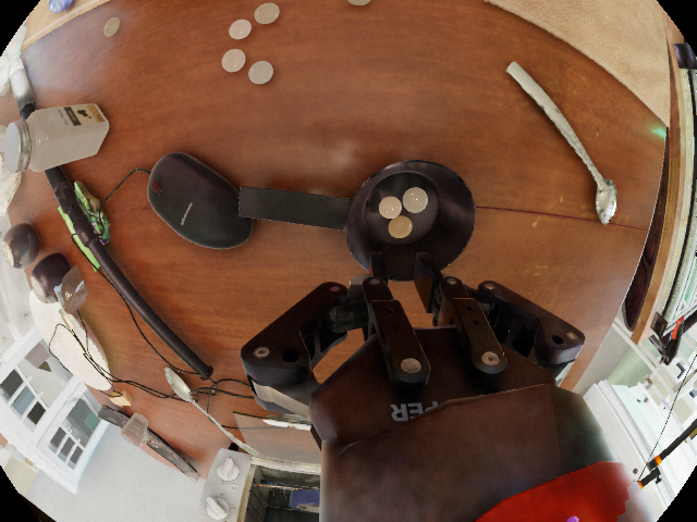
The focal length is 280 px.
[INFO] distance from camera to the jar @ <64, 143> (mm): 132
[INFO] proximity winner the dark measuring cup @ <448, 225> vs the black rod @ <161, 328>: dark measuring cup
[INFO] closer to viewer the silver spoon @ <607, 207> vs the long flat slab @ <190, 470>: silver spoon
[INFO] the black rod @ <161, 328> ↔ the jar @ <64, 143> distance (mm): 217
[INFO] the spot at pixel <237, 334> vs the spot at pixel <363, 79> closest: spot at pixel <363, 79>
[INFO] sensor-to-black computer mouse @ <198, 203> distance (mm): 185
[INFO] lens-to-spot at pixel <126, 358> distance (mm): 320
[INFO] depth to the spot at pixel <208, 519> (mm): 253
